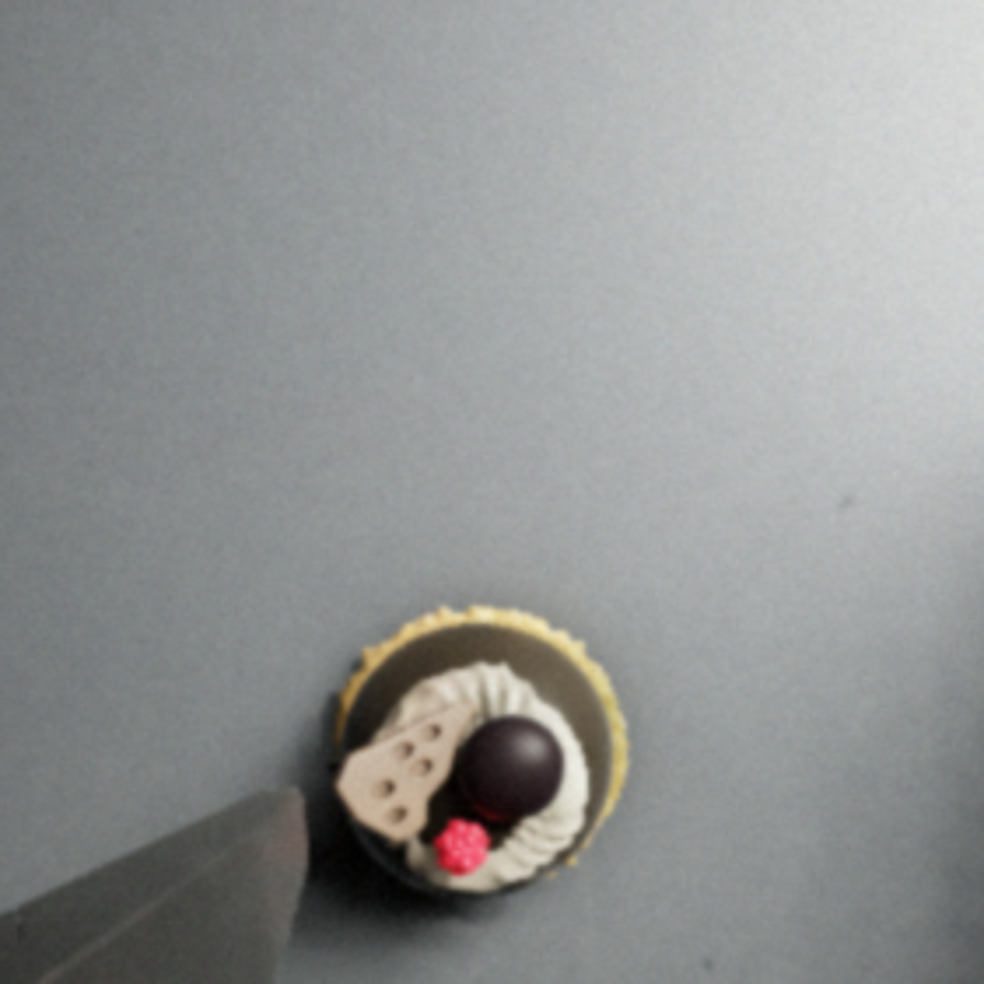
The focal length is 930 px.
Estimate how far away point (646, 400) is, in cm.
19.8
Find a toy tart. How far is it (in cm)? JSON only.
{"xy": [432, 719], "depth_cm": 16.2}
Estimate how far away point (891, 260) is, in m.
0.194
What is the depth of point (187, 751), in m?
0.209
